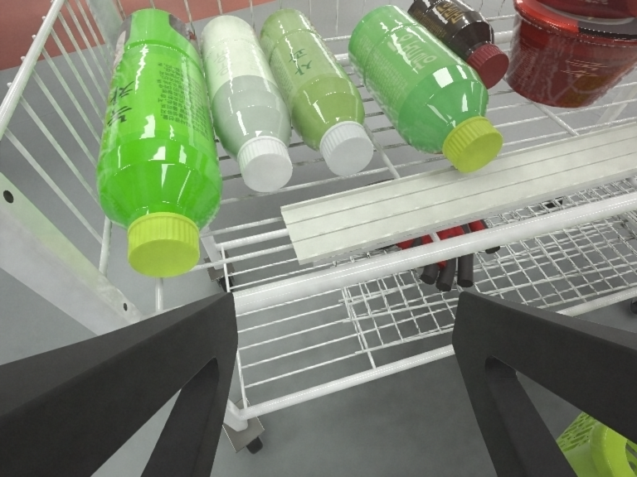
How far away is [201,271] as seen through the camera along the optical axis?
629 millimetres

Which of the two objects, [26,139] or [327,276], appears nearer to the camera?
[327,276]

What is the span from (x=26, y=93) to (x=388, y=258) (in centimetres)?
130.6

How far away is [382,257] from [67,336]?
60.0cm

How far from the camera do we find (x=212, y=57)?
0.812ft

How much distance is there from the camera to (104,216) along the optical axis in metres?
0.710

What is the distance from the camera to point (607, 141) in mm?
252

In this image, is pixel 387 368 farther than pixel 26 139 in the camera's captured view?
No

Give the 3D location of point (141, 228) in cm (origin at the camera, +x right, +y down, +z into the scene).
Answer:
(-8.0, -0.4, 14.9)

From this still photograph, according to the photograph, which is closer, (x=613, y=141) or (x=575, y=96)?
(x=613, y=141)

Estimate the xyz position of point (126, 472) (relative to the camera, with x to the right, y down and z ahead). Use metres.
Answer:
(-0.256, 0.313, 0.443)

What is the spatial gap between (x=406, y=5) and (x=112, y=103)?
1.603 m

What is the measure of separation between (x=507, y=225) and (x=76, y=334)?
650 millimetres

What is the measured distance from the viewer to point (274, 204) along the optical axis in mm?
729

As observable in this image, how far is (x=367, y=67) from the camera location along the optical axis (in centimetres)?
26.3

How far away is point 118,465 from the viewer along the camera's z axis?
447 mm

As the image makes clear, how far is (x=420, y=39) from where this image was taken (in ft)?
0.762
